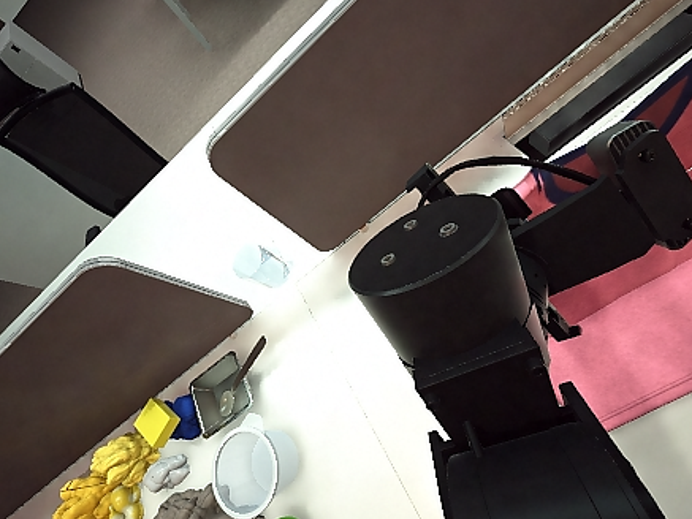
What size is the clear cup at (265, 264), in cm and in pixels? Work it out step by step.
Physical span ≈ 11.6 cm
Edge pixels: (236, 255), (289, 273)
Span in pixels = √((289 − 236)² + (273 − 255)²) = 56 px
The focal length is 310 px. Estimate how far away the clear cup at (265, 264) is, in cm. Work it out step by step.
Distance from the camera = focal length × physical span ÷ span in pixels = 310 × 11.6 ÷ 56 = 64.2 cm
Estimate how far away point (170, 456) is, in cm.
73.5
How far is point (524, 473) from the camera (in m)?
0.095
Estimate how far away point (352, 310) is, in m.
0.635
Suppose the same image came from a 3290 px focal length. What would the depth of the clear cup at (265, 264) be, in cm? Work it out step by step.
Distance from the camera = focal length × physical span ÷ span in pixels = 3290 × 11.6 ÷ 56 = 681.5 cm
